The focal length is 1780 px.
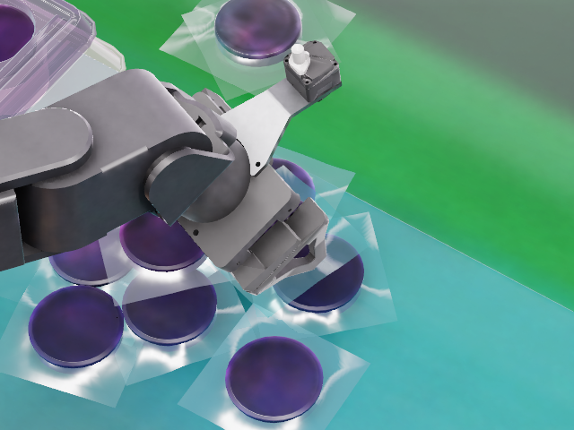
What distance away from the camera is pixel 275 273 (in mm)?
1087

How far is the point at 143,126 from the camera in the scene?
0.99 meters

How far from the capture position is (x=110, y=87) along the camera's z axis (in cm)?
100.6

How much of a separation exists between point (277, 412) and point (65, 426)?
136 mm

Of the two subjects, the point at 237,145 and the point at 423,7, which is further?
the point at 423,7

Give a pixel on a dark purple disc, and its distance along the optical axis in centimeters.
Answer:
(87,321), 116.4 centimeters

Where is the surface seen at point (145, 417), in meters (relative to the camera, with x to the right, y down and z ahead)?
(-0.090, 0.129, 1.135)

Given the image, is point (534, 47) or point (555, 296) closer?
point (555, 296)

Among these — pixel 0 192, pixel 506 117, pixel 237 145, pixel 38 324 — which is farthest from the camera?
pixel 506 117

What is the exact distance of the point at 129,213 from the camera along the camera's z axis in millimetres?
1011

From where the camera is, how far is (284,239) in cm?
108.1

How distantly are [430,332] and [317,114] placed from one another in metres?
0.20

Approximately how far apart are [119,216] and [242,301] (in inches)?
7.76

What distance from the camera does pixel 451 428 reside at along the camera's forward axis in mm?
1125

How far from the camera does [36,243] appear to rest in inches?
39.39

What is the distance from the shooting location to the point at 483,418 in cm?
112.9

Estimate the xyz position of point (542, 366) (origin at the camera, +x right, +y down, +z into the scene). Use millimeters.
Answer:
(164, 98, 1150)

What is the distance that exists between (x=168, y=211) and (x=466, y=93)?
34.3 centimetres
